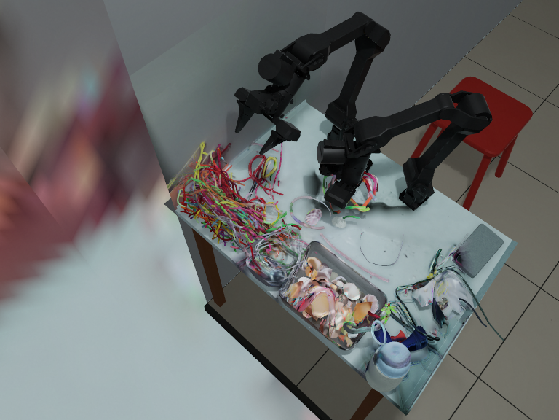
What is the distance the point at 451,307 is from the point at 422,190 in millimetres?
313

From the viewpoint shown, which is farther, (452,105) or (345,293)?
(345,293)

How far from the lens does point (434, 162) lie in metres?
1.297

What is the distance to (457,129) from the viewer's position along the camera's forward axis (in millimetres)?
1192

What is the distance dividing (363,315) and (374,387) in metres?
0.172

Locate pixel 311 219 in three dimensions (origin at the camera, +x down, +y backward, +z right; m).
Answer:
(0.026, -1.438, 0.092)

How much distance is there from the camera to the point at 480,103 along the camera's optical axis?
1.142 meters

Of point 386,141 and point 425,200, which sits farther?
point 425,200

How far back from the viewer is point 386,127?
3.829 ft

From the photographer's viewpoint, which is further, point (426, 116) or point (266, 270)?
point (266, 270)

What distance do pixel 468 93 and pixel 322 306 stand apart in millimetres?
616

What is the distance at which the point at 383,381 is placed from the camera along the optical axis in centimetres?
111.3

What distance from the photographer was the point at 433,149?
4.202ft

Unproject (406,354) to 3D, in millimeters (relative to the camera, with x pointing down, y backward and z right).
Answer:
(303, -1063, 268)

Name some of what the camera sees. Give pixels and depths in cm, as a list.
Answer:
- grey rectangular block [477, 246]: 137.8 cm
- white plastic bag [448, 287]: 131.2 cm

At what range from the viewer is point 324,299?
1277mm

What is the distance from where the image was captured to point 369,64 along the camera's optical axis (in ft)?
4.452

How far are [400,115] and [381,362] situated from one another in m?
0.553
